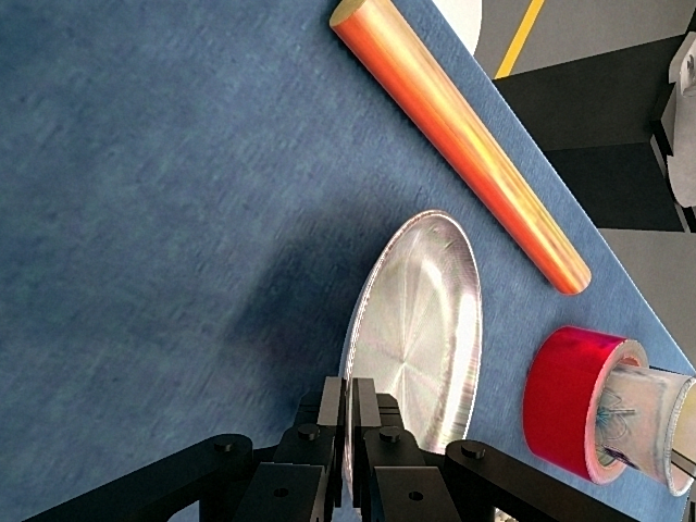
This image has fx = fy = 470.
1. Camera-to-red tape roll near (552, 394) range?
30.6 centimeters
2. Determine the distance from the stick near (544, 241) to the red tape roll near (552, 394).
10.5 centimeters
3. Which one is closer up, the stick near (544, 241) or the spot at pixel (268, 351)?
The spot at pixel (268, 351)
4. The spot at pixel (122, 412) is how far from the camera?
16.2 centimeters
5. What's the camera's distance to the spot at pixel (115, 60)?
15.0 centimeters
6. From where this photo was taken, how far away is the spot at pixel (410, 396)?
22.1 centimeters
7. Is the spot at pixel (604, 298) further away from the camera than the spot at pixel (306, 477)?
Yes
